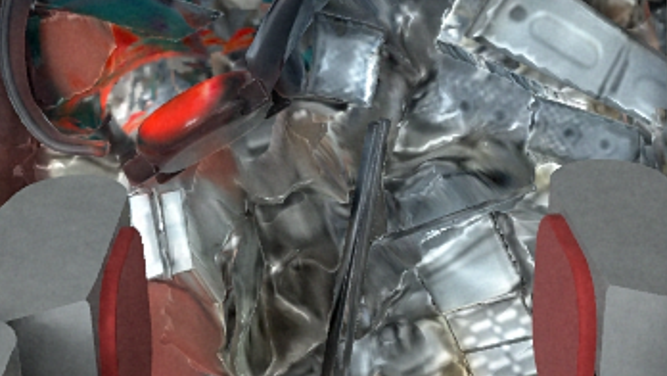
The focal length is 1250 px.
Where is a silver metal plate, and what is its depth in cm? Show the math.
Pixel: (562, 39)
Endpoints: (559, 82), (595, 9)
Size in the image = √((595 - 559)² + (82 - 9)²) = 81 px
Physical size ≈ 1.9 cm
Distance from the camera = focal length · physical size / size in the image = 1250 · 1.9 / 81 = 29.3 cm
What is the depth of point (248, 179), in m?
0.313
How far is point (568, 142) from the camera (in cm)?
29.5
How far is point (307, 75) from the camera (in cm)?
30.3
